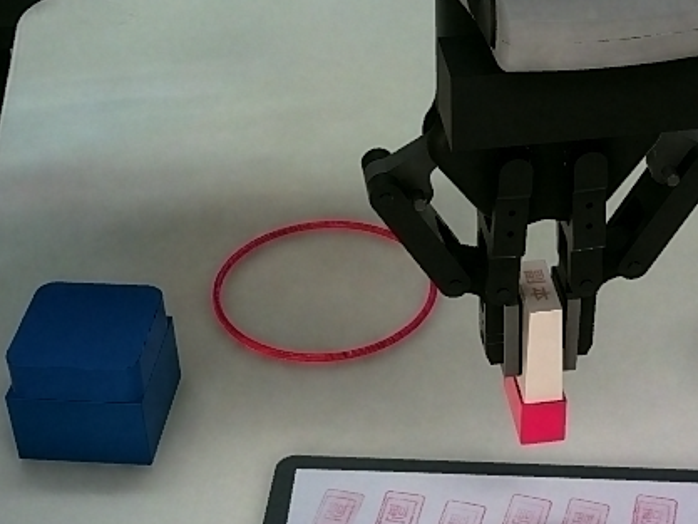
checking depth order, the blue block near 91,402 or point 223,265 nearer the camera? The blue block near 91,402
checking depth order, point 97,121 or point 571,421 nearer the camera? Point 571,421
checking depth order, point 422,277 or point 402,24 nearer the camera? Point 422,277
checking depth order, point 631,387 or point 451,81 nearer the camera? Point 451,81
distance point 223,265 and the blue block near 91,402 6.2 inches
how far is point 451,81 from point 571,421 in real life 12.2 inches
